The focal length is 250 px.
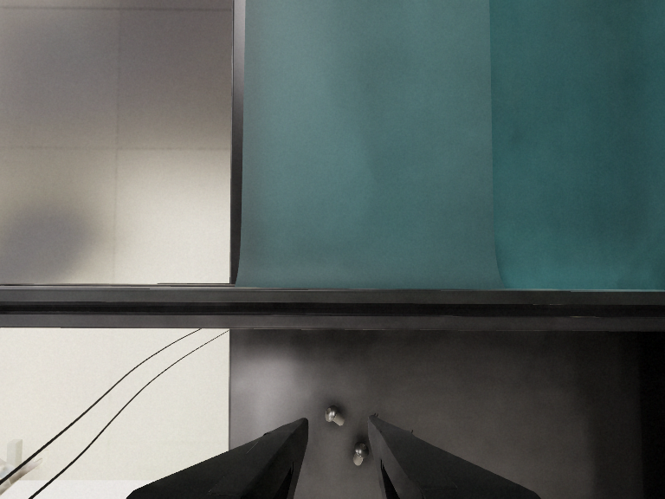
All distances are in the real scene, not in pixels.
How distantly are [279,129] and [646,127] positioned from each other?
0.678 ft

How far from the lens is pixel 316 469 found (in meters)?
0.142

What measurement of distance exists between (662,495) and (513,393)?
10.2 centimetres

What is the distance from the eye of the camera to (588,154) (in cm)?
14.1

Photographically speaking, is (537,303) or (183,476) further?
(537,303)

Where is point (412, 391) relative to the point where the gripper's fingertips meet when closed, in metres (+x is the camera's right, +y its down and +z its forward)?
(0.043, -0.005, 0.020)

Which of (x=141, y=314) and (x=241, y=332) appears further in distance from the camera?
(x=241, y=332)

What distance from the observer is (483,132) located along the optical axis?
0.463ft

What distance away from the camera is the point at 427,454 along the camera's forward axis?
0.243 feet

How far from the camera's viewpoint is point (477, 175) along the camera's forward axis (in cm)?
14.0

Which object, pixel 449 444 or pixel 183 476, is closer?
pixel 183 476

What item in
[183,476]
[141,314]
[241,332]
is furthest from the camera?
[241,332]

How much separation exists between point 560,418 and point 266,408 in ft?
0.549

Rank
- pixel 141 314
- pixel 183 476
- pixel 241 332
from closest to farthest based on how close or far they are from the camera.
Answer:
pixel 183 476 → pixel 141 314 → pixel 241 332

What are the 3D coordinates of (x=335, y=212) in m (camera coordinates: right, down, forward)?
(0.002, -0.020, 0.139)

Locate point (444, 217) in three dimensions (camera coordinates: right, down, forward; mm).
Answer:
(62, -18, 140)

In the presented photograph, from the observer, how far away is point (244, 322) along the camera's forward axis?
0.404 ft

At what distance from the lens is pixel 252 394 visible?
0.143 m

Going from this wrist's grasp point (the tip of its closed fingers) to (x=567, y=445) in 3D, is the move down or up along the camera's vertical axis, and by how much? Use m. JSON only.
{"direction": "down", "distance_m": 0.026}

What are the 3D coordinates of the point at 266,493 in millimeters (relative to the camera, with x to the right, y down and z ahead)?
(-18, 65, 67)

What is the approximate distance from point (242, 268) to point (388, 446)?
0.101 m

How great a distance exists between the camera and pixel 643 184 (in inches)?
5.55

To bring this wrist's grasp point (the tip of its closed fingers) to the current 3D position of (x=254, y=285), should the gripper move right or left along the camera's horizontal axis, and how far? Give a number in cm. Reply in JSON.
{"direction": "left", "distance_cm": 4.3}

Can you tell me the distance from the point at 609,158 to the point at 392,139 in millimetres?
122

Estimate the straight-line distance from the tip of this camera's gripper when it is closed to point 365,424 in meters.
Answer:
0.028

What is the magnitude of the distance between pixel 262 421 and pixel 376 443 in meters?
0.070

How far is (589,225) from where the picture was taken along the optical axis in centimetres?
14.0
